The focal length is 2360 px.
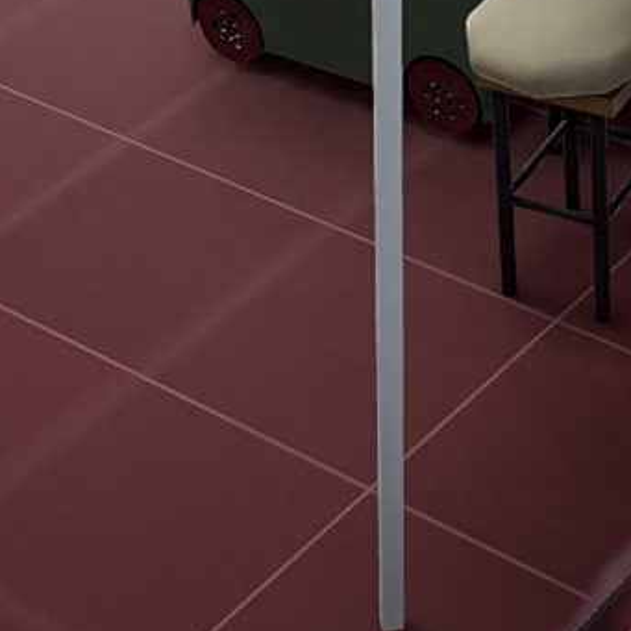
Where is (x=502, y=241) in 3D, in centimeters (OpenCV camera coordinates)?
(25.0, -9.9, 315.8)

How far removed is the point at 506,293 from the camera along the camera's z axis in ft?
10.535

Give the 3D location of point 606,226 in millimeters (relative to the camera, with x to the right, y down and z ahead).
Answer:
(377, -115, 3053)

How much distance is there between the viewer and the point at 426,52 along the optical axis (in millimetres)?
3450

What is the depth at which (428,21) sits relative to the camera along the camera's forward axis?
3411 mm

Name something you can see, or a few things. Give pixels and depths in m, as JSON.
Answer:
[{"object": "seat cushion", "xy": [587, 4], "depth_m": 2.934}, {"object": "stool", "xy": [507, 263], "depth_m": 3.178}]

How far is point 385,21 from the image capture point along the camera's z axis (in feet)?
7.367

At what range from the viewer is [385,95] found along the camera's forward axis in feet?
7.537

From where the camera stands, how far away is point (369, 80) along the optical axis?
355.9 cm

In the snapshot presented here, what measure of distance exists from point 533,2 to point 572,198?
44.1 cm

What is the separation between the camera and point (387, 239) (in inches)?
94.69

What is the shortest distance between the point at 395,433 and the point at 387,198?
31.3 centimetres

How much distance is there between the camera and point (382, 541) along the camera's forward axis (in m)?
2.663
